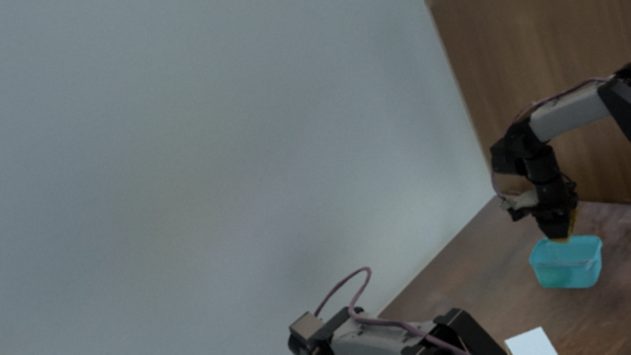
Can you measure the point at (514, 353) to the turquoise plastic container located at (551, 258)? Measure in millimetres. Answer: They're about 382 millimetres apart.
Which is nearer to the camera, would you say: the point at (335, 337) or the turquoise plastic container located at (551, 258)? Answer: The point at (335, 337) is closest.
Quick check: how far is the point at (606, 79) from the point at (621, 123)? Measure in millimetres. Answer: About 80 millimetres, straight-line.
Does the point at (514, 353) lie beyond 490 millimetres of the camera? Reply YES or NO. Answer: YES.
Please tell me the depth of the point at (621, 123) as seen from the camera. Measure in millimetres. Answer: Looks like 1125 millimetres.
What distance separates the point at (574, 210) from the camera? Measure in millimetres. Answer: Roughly 1405 millimetres.
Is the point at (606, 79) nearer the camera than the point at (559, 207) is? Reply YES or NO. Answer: YES.
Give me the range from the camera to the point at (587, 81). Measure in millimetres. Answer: The camera is 1184 millimetres from the point at (587, 81).
